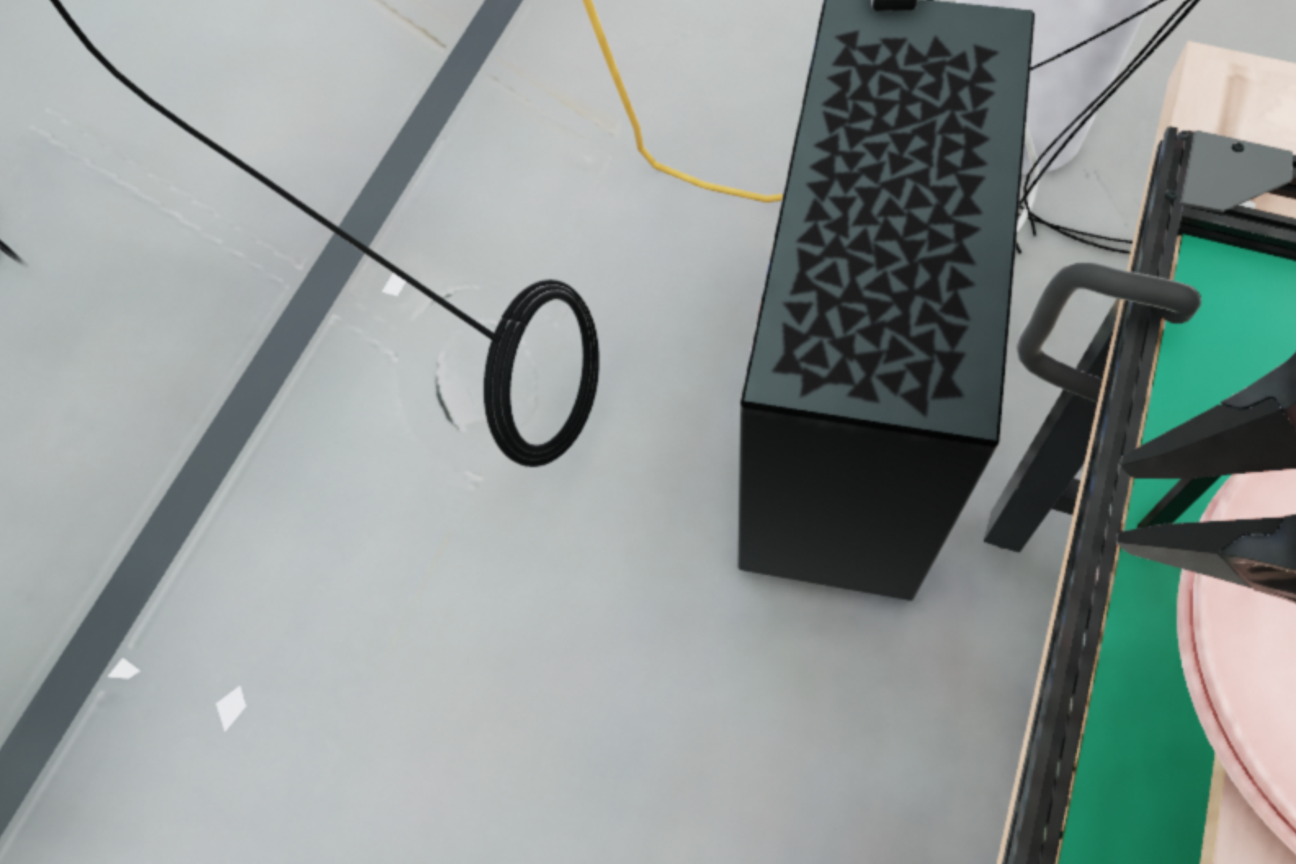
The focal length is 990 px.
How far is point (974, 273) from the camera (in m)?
0.970
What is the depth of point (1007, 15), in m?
1.114
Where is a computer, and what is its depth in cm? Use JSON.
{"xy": [898, 177], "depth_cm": 102.5}
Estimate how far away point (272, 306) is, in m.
1.598
